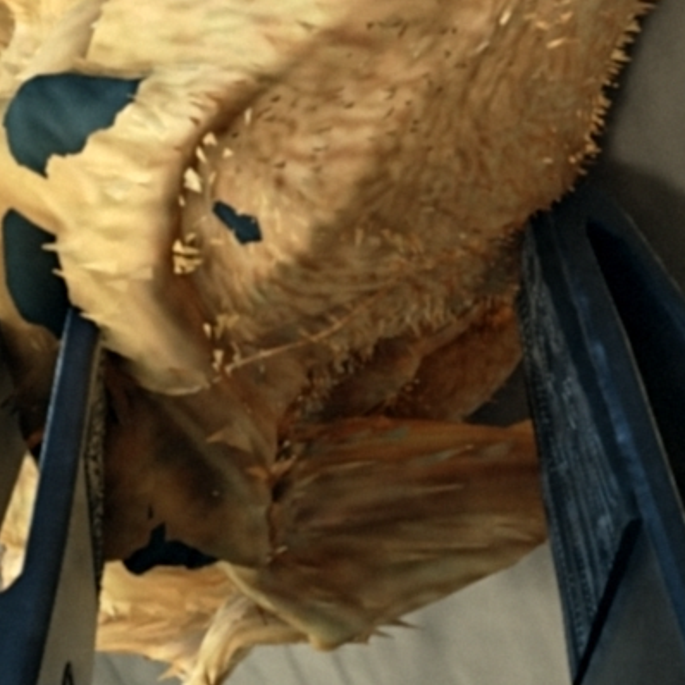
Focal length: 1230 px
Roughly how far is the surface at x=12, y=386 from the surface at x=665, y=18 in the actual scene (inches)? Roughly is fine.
3 inches

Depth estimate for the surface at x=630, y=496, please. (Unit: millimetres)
88 millimetres

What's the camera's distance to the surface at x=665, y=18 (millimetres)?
119 millimetres

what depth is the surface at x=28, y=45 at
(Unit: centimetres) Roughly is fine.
11 centimetres

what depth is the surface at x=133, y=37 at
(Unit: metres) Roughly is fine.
0.09 metres

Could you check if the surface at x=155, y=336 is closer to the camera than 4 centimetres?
no

